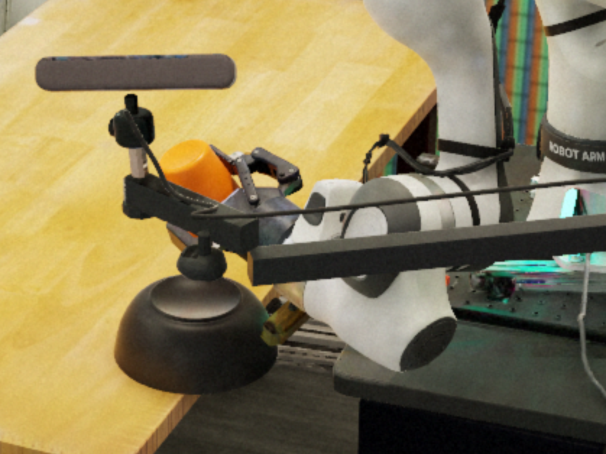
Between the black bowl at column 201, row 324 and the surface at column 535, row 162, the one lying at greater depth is the surface at column 535, row 162.
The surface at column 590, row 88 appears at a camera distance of 2.42 metres.
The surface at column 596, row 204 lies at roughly 2.47 metres from the camera.
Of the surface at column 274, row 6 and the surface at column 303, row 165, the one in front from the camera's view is the surface at column 303, row 165.
